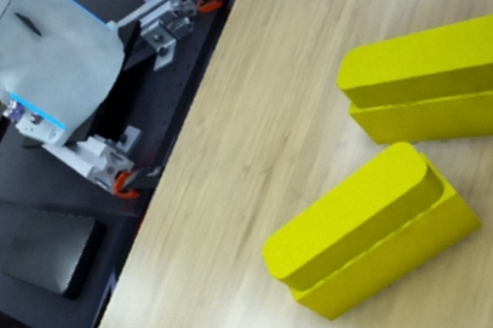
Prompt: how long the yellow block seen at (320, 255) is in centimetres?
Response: roughly 9.5 centimeters

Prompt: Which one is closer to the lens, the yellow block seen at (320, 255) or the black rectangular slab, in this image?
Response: the yellow block

